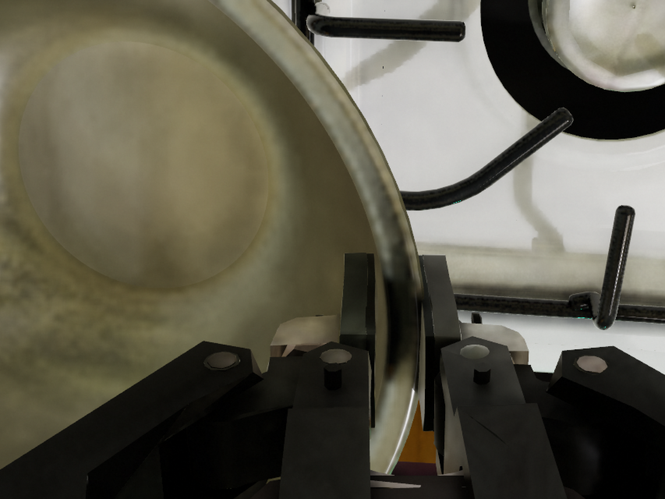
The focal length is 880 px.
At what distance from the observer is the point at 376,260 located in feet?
0.730

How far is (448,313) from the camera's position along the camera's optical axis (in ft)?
0.540

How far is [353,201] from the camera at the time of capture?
0.237m

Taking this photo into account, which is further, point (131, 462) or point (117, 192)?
point (117, 192)

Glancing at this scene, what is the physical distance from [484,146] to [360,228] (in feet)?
0.408

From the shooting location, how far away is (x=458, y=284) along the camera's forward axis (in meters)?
0.353

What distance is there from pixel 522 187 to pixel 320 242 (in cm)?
12.5

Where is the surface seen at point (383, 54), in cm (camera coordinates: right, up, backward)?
(2.0, 7.4, -33.3)

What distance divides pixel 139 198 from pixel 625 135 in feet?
0.749

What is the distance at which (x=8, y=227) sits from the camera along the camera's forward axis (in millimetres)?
277

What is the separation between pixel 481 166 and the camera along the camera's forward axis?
1.138 ft

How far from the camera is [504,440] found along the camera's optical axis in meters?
0.121

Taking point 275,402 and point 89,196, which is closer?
point 275,402

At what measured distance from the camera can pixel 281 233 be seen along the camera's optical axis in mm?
265

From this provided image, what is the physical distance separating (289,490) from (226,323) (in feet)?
0.543

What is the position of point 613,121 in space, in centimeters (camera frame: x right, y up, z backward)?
(12.5, 5.7, -38.8)

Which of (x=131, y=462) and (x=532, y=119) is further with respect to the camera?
(x=532, y=119)
